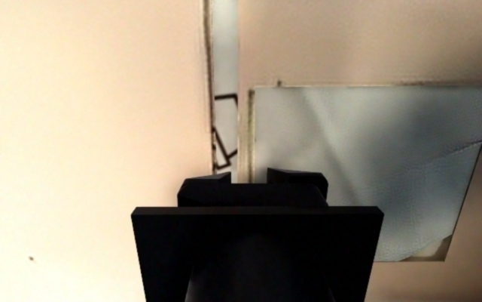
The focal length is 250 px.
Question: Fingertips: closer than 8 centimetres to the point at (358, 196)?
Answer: no

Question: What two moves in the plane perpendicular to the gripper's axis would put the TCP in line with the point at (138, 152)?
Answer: Go 9.5 centimetres to the left and 1.7 centimetres up.

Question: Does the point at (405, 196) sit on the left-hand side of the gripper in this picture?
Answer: no

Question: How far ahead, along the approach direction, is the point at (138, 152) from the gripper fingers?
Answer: 1.3 centimetres from the fingertips.

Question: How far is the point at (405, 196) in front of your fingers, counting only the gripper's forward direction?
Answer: Roughly 1.2 centimetres ahead of the tips.

